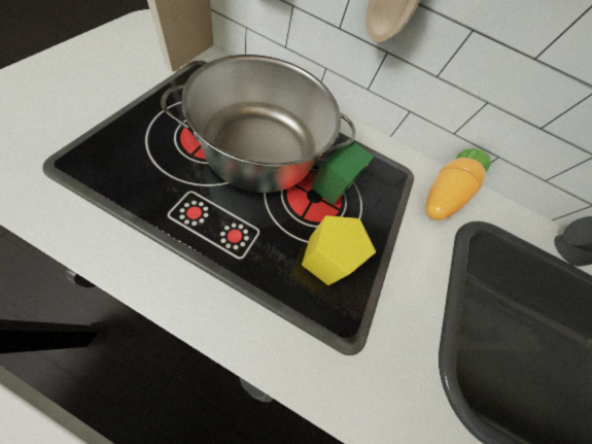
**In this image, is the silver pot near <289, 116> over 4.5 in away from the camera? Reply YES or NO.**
YES

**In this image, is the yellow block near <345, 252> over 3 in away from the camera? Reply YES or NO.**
YES

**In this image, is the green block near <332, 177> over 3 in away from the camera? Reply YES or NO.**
YES

